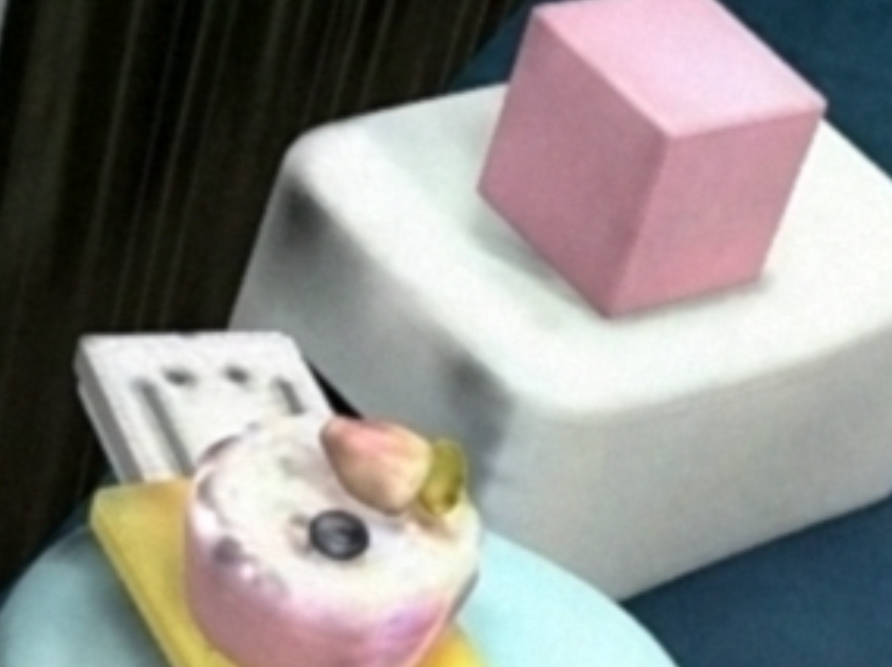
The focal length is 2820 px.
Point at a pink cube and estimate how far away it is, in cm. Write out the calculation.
Location: (683, 201)
Edges: (505, 93), (788, 204)
Size in pixels = sqrt((788 - 505)^2 + (204 - 93)^2) = 304 px
True size: about 9.6 cm
Depth = focal length * true size / size in pixels = 2820 * 9.6 / 304 = 89.1 cm
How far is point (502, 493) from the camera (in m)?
0.866
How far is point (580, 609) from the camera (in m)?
0.773
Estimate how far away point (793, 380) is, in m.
0.910
